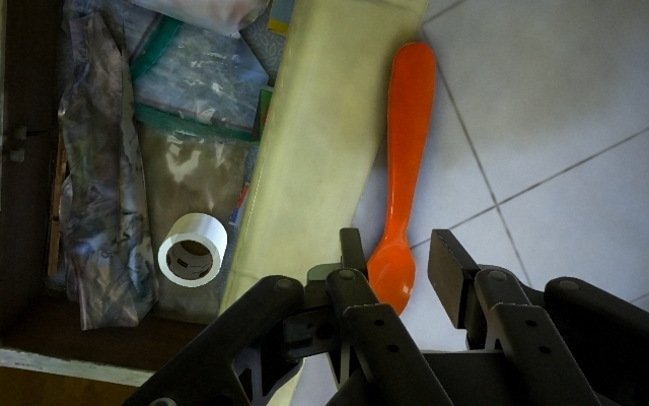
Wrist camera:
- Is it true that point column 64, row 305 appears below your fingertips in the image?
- Yes.
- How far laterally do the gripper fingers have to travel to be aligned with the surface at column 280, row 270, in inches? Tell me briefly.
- 2.0 inches to the left, approximately.
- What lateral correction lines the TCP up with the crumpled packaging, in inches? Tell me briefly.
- Approximately 8.6 inches to the left.
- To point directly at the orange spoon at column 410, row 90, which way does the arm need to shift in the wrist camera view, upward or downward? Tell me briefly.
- Nudge it up.
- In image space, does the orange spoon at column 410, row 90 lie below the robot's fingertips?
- No.
